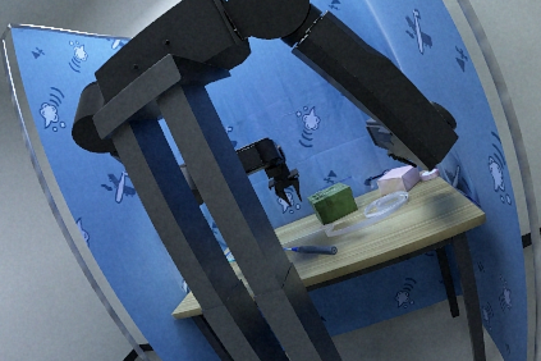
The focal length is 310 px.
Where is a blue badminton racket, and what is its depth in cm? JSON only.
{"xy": [301, 250], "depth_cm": 96.2}
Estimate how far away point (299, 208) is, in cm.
137.8
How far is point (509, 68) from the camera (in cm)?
116.9
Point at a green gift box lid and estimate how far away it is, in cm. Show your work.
Pixel: (326, 197)
Endpoints: (311, 204), (350, 186)
Apparent size = √((350 − 311)² + (204 − 186)²) = 43 px
Real size ≈ 16.2 cm
Distance from the camera = focal length × real size / apparent size = 310 × 16.2 / 43 = 116.8 cm
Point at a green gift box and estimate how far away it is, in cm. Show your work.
Pixel: (331, 215)
Endpoints: (317, 217), (356, 204)
Apparent size = √((356 − 317)² + (217 − 204)²) = 41 px
Real size ≈ 15.7 cm
Distance from the camera = focal length × real size / apparent size = 310 × 15.7 / 41 = 118.7 cm
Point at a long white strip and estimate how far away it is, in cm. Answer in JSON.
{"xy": [384, 209], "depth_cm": 99.6}
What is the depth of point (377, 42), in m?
1.08
